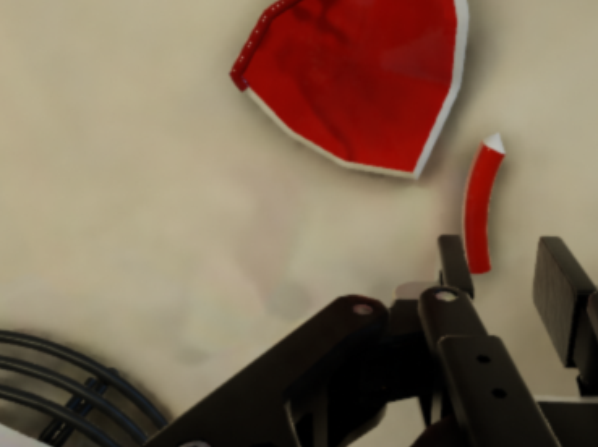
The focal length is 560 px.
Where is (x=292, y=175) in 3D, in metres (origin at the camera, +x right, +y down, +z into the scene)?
(-0.001, -0.019, 0.224)

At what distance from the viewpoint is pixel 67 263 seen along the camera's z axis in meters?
0.256

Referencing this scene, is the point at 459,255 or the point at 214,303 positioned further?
the point at 214,303

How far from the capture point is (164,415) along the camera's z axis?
0.913 ft

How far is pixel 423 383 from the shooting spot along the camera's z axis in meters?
0.120

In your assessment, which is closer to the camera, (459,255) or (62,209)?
(459,255)

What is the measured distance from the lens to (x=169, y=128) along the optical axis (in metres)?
0.227

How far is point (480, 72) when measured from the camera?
0.196m

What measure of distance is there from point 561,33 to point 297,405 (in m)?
0.163

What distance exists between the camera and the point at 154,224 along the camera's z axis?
243 millimetres

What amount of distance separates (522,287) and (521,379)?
0.150 metres

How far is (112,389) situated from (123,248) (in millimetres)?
72

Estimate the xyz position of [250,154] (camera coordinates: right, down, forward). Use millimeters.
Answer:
(-17, -27, 224)

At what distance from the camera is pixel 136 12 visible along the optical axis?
0.213 metres

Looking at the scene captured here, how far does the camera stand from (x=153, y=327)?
26.1 centimetres

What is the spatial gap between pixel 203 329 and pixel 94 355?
52mm
